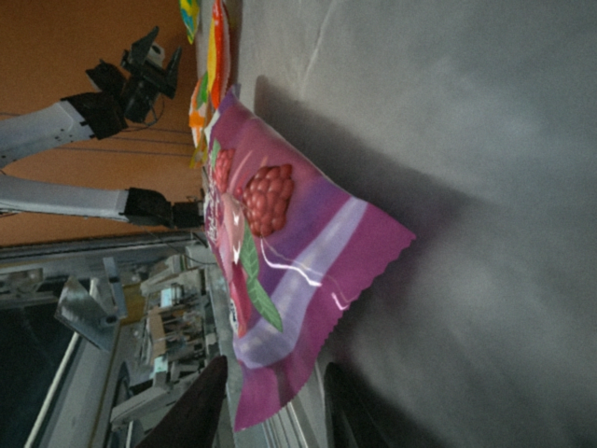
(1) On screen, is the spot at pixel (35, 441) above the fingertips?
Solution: No.
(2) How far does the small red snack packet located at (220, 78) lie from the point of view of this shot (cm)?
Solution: Estimated at 18 cm.
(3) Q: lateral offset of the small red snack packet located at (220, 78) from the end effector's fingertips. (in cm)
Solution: About 6 cm left.
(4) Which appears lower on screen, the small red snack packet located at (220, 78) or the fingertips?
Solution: The fingertips are lower in the image.
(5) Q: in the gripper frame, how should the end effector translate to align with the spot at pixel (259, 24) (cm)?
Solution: 1 cm left and 17 cm up.
